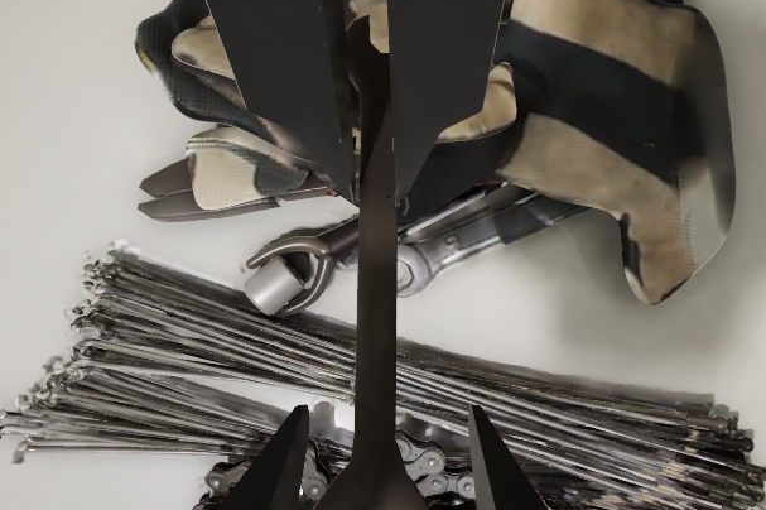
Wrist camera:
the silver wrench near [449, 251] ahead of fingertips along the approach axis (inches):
4.6
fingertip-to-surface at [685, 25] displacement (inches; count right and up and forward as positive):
(4.4, 2.5, 5.5)
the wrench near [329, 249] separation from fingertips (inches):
4.6
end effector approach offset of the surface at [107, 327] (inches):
3.8
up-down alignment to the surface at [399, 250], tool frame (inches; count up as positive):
-0.9
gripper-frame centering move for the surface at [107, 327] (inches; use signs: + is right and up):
(-4.6, -1.8)
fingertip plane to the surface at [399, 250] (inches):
4.6
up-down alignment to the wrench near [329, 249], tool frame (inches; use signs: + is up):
-0.7
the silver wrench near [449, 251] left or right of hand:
right
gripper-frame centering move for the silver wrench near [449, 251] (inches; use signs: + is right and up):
(0.9, -0.9)
